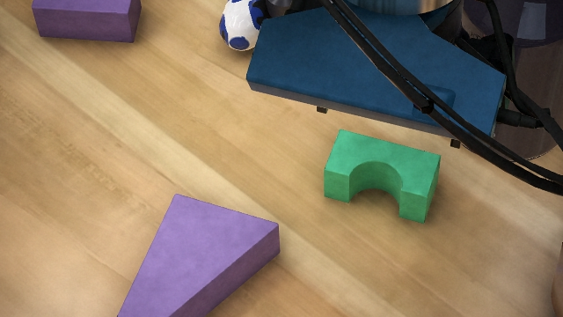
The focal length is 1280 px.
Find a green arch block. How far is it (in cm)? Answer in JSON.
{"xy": [409, 169], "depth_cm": 88.0}
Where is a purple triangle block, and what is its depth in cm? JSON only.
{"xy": [213, 246], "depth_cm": 84.8}
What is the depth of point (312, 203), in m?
0.909
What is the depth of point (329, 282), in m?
0.874
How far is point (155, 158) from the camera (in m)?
0.935
